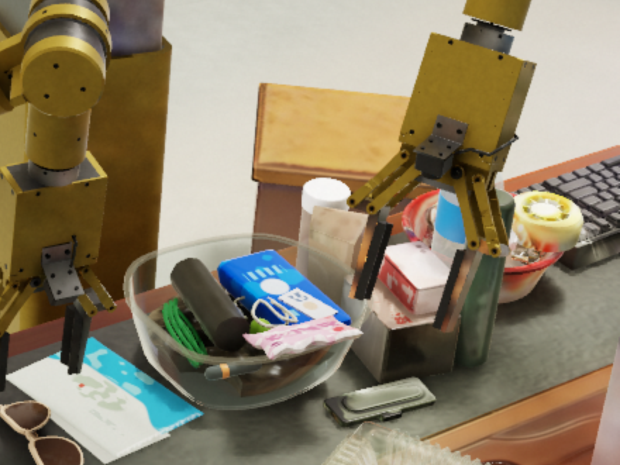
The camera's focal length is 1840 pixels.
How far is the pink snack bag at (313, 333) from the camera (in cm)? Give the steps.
True span ≈ 8.9 cm
Endpoints: (255, 348), (349, 325)
Span in pixels = √((349 - 255)² + (348 - 325)²) = 97 px
Depth = focal length · true span / span in pixels = 1840 · 8.9 / 97 = 168.8 cm
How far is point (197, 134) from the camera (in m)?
3.380
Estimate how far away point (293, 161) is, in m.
2.666
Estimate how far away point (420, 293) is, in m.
1.777
